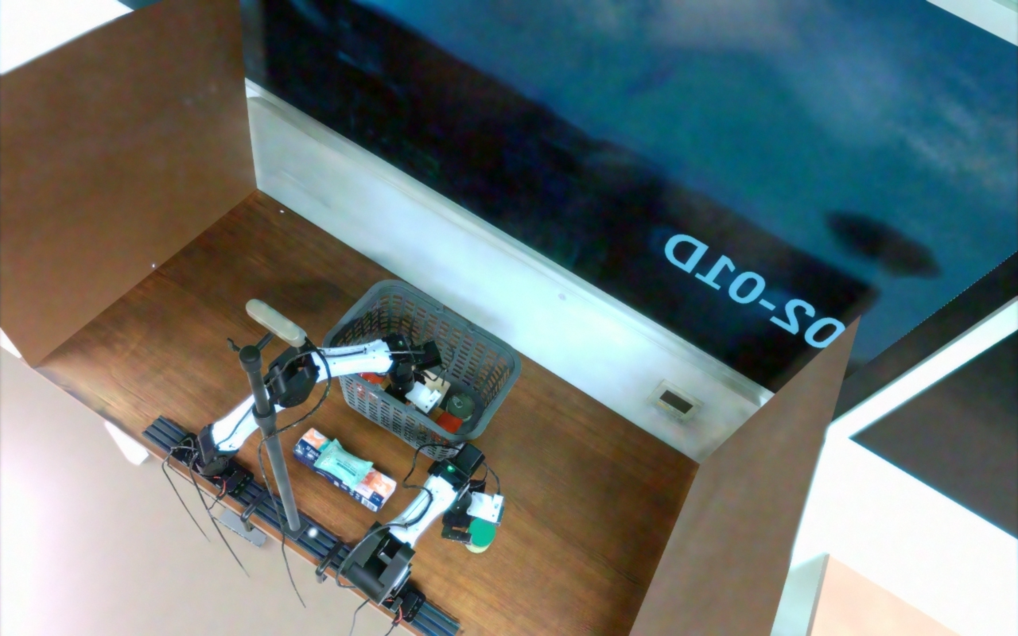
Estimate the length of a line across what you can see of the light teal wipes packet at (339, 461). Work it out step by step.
True size ~ 12.0 cm
Endpoints: (323, 451), (363, 477)
Size in pixels = sqrt((363 - 323)**2 + (477 - 451)**2) = 48 px
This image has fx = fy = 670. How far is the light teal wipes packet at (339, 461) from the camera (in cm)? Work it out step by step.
Depth = focal length * true size / size in pixels = 670 * 12.0 / 48 = 167.5 cm
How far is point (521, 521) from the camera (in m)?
1.73
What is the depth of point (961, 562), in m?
1.66
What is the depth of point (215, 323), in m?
1.85
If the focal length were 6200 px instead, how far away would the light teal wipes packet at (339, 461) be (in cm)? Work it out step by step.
Depth = focal length * true size / size in pixels = 6200 * 12.0 / 48 = 1550.0 cm
